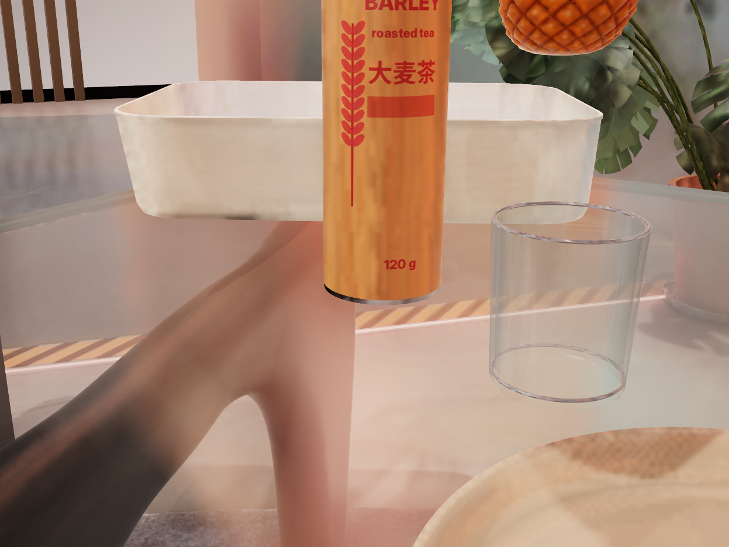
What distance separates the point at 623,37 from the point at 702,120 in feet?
0.80

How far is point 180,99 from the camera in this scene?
76.4 centimetres

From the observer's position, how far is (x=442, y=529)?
0.725 feet

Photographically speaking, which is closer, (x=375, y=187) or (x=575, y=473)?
(x=575, y=473)

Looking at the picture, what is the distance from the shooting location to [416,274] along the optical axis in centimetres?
43.5

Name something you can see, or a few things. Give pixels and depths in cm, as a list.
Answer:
- white container (229, 176): 57.4 cm
- empty glass (550, 298): 31.0 cm
- orange tea caddy (381, 73): 39.7 cm

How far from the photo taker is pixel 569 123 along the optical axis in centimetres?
55.3

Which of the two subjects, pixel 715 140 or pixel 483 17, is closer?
pixel 483 17

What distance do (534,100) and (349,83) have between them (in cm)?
40.9

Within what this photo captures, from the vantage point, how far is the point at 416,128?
16.11 inches

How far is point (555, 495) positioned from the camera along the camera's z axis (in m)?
0.26

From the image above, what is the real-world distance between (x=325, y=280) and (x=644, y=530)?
0.24 meters

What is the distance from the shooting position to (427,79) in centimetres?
40.5

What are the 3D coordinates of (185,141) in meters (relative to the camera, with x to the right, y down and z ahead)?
(-0.122, -0.090, 0.564)

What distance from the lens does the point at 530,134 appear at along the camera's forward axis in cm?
55.4

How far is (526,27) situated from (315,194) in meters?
0.18

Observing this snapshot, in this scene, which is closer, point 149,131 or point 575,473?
point 575,473

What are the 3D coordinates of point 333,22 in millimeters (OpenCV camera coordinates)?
(-15, -122, 402)
